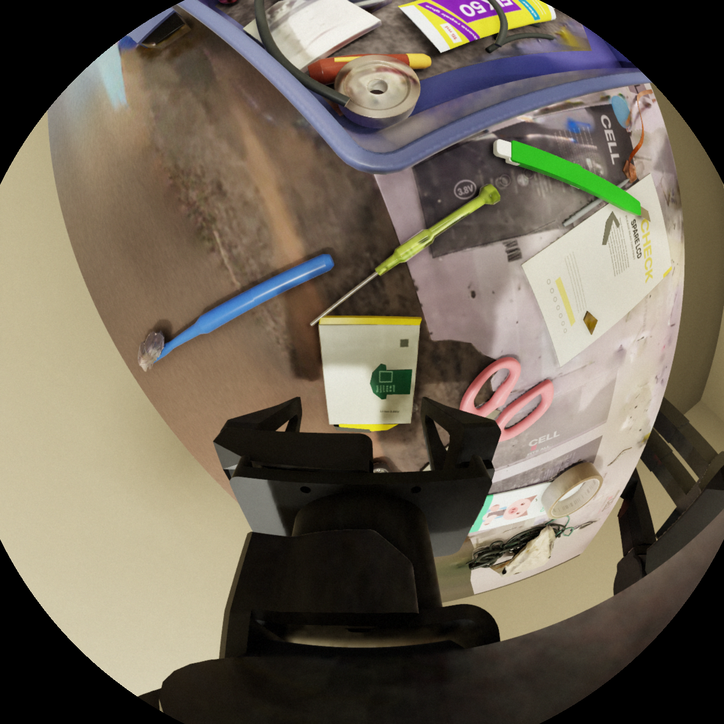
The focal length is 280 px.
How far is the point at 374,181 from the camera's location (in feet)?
0.494

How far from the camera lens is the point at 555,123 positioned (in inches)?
4.50

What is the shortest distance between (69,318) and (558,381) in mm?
482

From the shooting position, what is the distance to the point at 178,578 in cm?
18.4

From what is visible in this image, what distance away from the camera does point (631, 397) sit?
0.225m

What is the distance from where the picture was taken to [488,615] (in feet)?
0.154

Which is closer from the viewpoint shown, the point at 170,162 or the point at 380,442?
the point at 170,162

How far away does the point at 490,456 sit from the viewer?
124 mm

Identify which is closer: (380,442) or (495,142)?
(495,142)

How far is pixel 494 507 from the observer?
30.0 cm

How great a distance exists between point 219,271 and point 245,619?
202 mm

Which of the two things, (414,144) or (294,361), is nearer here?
(414,144)

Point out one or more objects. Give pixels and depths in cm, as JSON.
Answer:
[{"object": "white paper leaflet", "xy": [638, 255], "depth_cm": 15.0}, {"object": "pink scissors", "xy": [497, 399], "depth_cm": 21.5}, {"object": "brown packing tape roll", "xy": [587, 474], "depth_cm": 24.9}, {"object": "blue brush", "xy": [156, 349], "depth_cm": 18.7}, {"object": "white rectangular box", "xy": [357, 396], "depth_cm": 21.9}]

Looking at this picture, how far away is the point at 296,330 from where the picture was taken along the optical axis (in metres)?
0.199

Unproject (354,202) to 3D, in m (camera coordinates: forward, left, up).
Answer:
(0.158, 0.005, 0.102)

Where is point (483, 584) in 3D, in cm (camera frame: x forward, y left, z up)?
(49.4, -30.6, -55.8)

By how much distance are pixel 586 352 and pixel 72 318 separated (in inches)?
19.76

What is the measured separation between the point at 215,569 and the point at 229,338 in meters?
0.281
